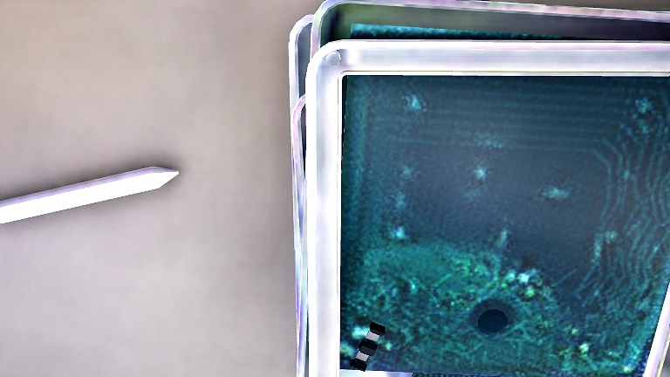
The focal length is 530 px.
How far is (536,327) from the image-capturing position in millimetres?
158

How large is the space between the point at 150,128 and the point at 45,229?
0.060 meters

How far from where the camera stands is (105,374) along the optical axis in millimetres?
229

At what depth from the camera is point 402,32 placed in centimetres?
13.2

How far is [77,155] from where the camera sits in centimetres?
20.1

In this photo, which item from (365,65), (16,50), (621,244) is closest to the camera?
(365,65)

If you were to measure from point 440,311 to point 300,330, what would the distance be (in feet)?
0.135

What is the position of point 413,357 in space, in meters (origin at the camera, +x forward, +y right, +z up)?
(0.161, 0.024, -0.051)

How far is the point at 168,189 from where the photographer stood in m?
0.205

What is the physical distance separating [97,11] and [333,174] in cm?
11.3

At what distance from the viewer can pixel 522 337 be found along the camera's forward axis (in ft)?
0.522

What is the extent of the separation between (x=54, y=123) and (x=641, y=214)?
198 millimetres

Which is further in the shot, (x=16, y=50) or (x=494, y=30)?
(x=16, y=50)

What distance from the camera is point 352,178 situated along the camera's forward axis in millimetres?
144

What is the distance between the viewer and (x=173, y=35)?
18.9cm

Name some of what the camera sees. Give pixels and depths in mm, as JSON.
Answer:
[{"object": "white-framed teal panel", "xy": [328, 126], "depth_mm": 132}, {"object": "white stylus", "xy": [69, 199], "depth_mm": 197}]

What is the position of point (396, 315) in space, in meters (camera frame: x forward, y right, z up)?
(0.156, 0.018, -0.037)

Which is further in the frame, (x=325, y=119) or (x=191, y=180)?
(x=191, y=180)
